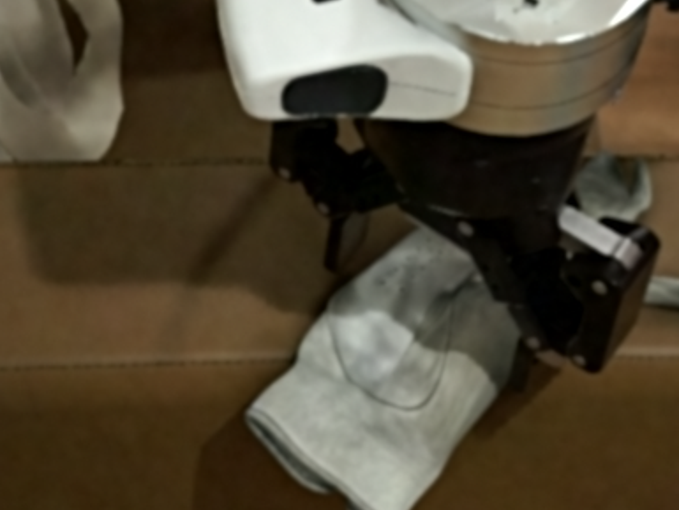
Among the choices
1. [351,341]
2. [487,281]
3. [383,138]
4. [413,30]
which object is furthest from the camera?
[351,341]

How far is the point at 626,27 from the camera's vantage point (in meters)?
0.695

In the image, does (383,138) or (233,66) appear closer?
(233,66)

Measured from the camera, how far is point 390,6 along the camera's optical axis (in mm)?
697

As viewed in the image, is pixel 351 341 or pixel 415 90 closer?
pixel 415 90

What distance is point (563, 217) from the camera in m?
0.791

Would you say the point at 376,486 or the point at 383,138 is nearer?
the point at 383,138

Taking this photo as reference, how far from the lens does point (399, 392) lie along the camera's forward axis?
874 millimetres

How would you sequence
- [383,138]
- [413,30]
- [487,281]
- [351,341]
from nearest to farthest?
[413,30] → [383,138] → [487,281] → [351,341]

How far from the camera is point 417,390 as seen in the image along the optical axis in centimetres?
87.3

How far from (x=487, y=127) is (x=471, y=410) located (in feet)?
0.591

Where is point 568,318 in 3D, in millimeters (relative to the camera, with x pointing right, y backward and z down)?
(80, -828, 22)

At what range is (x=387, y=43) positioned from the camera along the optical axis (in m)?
0.692

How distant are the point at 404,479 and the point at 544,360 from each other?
0.065 m

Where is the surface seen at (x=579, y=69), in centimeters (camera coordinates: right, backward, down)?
(7.0, -69.7, -5.4)

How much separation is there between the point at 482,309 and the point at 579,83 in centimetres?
19.5

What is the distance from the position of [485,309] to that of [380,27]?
8.39 inches

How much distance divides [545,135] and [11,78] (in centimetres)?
41.1

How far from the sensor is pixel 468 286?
897 millimetres

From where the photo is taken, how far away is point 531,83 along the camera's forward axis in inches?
27.44

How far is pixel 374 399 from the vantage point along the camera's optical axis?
2.848 ft

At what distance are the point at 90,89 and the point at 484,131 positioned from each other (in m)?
0.433

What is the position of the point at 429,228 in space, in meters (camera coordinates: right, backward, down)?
(0.031, -0.827, -0.009)
